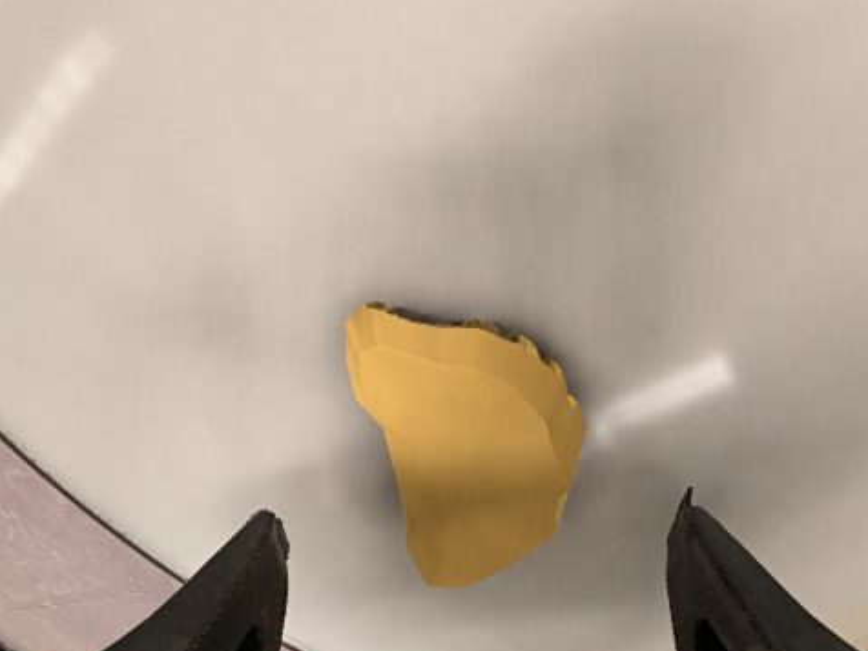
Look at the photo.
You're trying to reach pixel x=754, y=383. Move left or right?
right
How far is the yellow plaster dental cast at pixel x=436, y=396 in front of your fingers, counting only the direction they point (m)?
about 0.013m
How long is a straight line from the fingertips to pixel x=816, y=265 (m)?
about 0.076m
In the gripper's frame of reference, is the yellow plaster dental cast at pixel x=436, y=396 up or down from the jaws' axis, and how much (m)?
0.021m up
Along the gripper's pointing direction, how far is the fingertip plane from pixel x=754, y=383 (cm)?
about 2.3cm
